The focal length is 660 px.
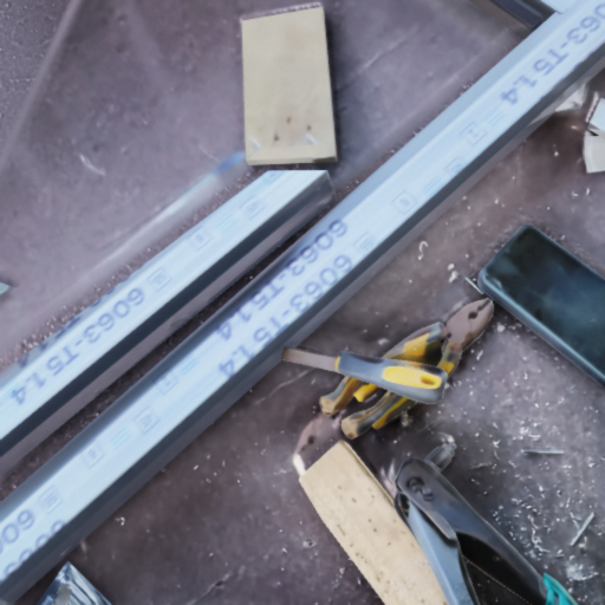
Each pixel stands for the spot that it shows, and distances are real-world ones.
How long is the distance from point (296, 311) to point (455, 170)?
21.3cm

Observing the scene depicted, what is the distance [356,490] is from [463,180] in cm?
32.9

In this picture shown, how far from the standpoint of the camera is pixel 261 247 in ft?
2.30

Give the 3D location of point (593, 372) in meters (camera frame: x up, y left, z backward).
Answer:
(-0.066, -0.274, -0.621)

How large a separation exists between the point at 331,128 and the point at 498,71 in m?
0.19

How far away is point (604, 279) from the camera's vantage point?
0.64 meters

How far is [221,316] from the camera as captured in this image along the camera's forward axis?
664mm

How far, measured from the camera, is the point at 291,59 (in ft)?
2.59

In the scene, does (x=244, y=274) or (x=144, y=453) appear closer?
(x=144, y=453)

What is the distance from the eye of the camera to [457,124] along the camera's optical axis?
0.68 meters

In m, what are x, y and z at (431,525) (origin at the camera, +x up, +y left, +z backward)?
(-0.193, -0.112, -0.573)

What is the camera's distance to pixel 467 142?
667 millimetres

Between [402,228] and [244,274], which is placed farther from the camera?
[244,274]

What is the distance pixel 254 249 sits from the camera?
695mm

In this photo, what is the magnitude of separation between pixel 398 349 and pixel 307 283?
0.11 meters

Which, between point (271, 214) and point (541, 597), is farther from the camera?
point (271, 214)

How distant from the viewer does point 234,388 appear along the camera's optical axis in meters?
0.67
